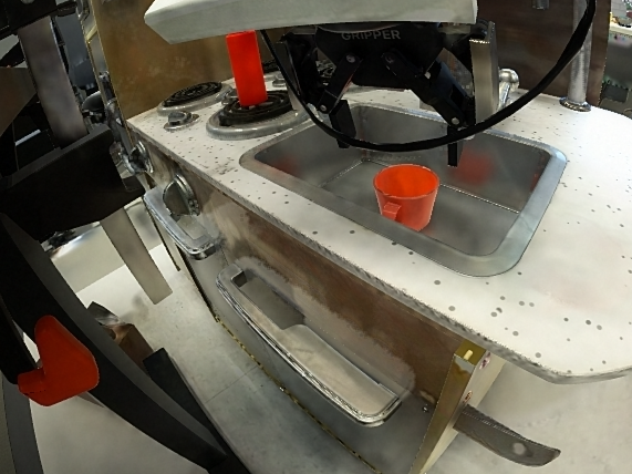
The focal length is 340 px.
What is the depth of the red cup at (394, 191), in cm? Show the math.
True size ≈ 5.4 cm
Opposite edges: (373, 185), (433, 202)
Size in the image = √((433 − 373)² + (202 − 185)²) = 62 px
Distance = focal length × true size / size in the image = 340 × 5.4 / 62 = 29.6 cm
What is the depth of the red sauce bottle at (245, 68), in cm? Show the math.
True size ≈ 3.3 cm
Opposite edges: (232, 71), (261, 65)
Size in the image = √((261 − 232)² + (71 − 65)²) = 30 px
Distance = focal length × true size / size in the image = 340 × 3.3 / 30 = 37.4 cm
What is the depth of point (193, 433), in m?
0.401
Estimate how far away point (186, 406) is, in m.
0.576
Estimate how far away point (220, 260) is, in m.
0.434
